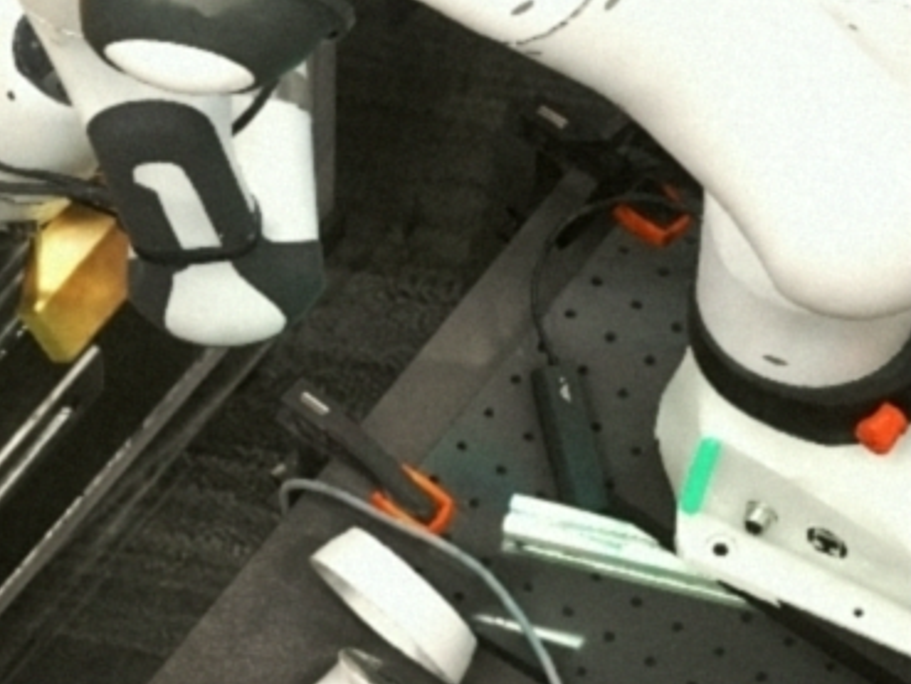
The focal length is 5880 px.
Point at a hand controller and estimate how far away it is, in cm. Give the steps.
Location: (428, 623)
Edge pixels: (329, 541), (466, 667)
Size in the image = √((466 − 329)² + (667 − 541)²) = 186 px
Real size ≈ 9.4 cm
Distance = focal length × real size ÷ size in the image = 5880 × 9.4 ÷ 186 = 297.2 cm
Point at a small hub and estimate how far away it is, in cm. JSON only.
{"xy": [551, 396], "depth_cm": 309.7}
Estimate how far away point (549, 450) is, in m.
3.08
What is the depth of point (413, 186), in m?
4.11
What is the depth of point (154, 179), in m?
2.85
